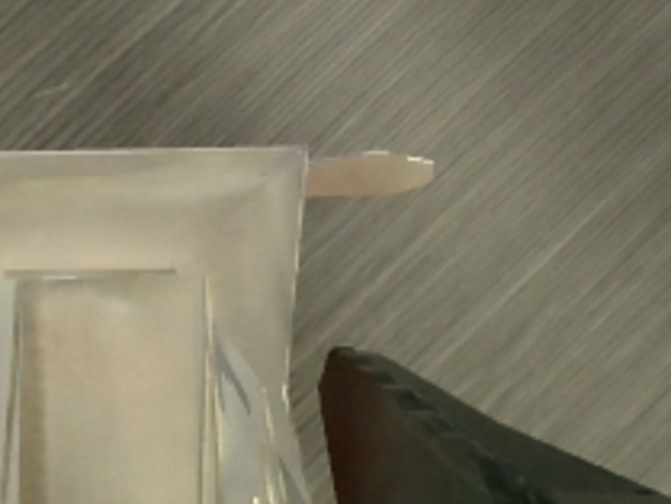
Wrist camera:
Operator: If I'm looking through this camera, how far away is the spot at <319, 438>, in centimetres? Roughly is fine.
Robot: 27 centimetres
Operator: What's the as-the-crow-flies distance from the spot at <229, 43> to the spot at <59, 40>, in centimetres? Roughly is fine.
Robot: 5 centimetres
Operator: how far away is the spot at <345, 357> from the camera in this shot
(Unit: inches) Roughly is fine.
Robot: 6 inches
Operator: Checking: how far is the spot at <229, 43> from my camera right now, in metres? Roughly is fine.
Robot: 0.27 metres
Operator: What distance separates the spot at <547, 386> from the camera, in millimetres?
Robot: 281 millimetres
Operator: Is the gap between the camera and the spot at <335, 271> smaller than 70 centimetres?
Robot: Yes
